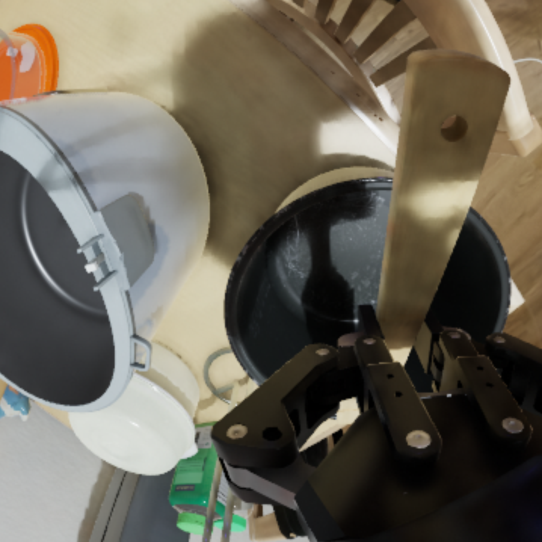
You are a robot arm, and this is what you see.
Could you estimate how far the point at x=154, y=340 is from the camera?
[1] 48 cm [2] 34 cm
1
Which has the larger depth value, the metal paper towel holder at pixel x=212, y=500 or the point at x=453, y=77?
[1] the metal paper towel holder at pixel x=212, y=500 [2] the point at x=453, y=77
1
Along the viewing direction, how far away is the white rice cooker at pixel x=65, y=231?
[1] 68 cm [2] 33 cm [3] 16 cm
2
